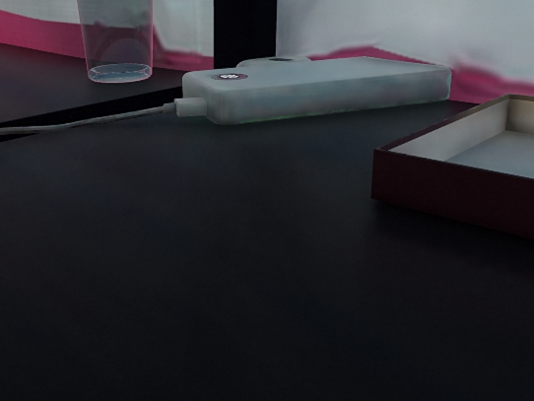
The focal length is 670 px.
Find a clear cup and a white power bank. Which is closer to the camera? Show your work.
Clear cup: at (110, 40), depth ≈ 51.8 cm
White power bank: at (315, 85), depth ≈ 36.7 cm
Depths: 36.7 < 51.8
Closer: white power bank
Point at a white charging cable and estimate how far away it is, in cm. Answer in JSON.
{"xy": [197, 106], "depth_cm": 36.5}
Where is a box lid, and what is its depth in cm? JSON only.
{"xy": [494, 164], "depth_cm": 27.6}
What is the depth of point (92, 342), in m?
0.164
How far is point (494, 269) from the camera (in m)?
0.193
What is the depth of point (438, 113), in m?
0.372
